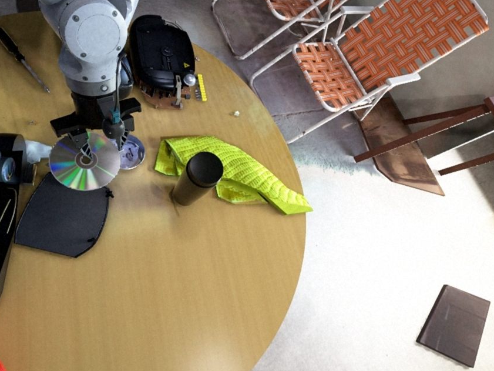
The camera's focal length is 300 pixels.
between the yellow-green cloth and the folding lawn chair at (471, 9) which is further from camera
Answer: The folding lawn chair
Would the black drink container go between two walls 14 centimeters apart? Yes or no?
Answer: Yes
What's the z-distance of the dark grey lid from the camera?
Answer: 58.7 centimeters
